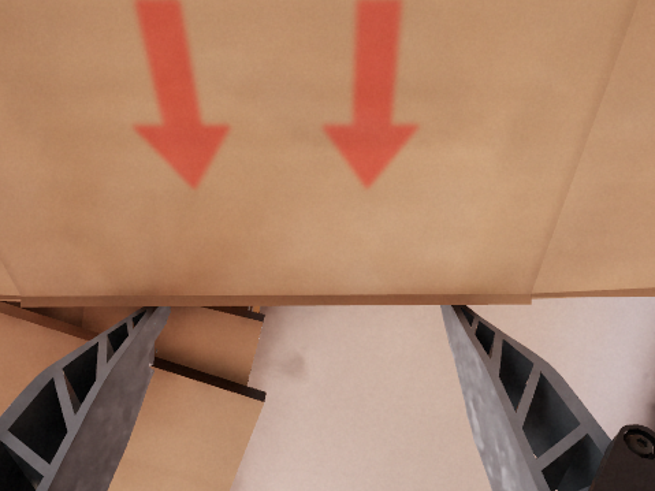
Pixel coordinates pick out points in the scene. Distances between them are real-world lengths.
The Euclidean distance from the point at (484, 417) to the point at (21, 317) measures 14.9 centimeters.
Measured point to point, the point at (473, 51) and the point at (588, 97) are 2.7 centimeters apart.
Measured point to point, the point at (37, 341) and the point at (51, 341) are 0.5 centimeters apart.
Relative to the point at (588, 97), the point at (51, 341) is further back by 6.5 centimeters.
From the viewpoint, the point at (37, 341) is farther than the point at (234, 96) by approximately 6.6 centimeters.
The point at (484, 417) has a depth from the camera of 11.4 centimeters.
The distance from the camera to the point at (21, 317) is 16.2 centimeters.
